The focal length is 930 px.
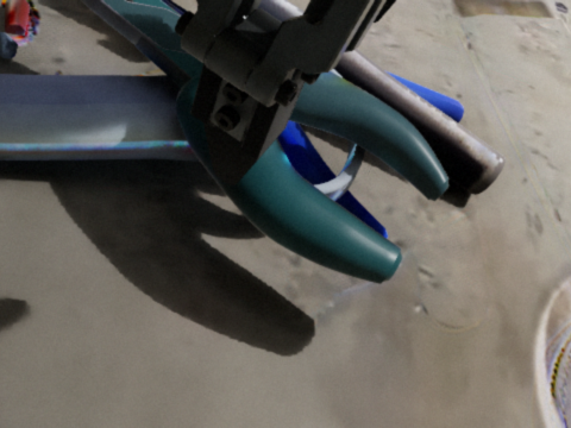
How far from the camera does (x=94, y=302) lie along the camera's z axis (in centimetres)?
27.4

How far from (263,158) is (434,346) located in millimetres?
86

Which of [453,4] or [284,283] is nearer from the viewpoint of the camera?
[284,283]

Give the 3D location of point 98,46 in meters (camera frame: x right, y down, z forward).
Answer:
(-0.068, -0.060, 0.337)

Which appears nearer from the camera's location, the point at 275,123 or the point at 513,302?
the point at 275,123

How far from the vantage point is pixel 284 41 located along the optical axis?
0.183 meters

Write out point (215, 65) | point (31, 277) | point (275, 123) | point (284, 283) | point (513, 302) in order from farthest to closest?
point (513, 302)
point (284, 283)
point (31, 277)
point (275, 123)
point (215, 65)

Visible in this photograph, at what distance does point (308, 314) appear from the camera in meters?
0.297

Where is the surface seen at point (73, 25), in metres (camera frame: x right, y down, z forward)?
(-0.077, -0.068, 0.339)

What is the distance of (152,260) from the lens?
0.289 metres

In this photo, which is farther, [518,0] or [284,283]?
[518,0]

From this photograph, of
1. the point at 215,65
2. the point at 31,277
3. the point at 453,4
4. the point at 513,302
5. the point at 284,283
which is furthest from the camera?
the point at 453,4

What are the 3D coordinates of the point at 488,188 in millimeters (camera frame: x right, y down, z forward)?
(79, -10, 362)

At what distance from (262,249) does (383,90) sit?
0.256ft

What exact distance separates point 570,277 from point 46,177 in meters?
0.193

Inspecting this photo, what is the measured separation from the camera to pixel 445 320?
1.032 feet

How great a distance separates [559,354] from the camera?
0.323 meters

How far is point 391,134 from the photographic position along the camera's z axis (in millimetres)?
305

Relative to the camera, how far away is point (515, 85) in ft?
1.340

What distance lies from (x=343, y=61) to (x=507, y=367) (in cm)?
12.2

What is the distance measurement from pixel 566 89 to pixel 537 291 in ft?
0.406

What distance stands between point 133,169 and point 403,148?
8.9 cm

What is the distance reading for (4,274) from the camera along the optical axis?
0.885 feet
